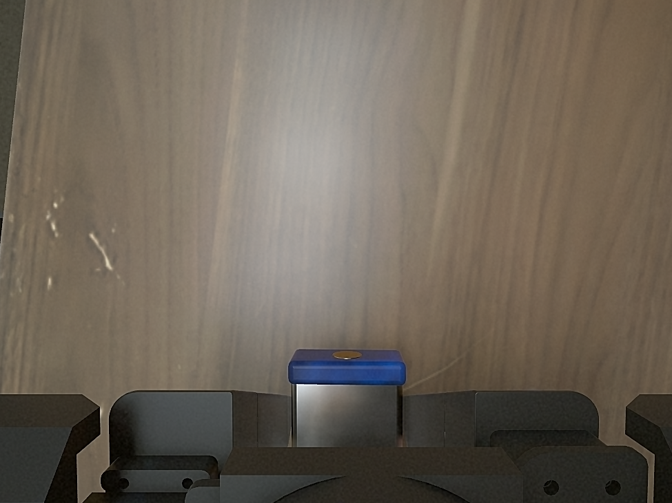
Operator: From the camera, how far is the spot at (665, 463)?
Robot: 0.088 m
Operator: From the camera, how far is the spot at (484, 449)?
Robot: 0.085 m
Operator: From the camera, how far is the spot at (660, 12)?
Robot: 0.227 m
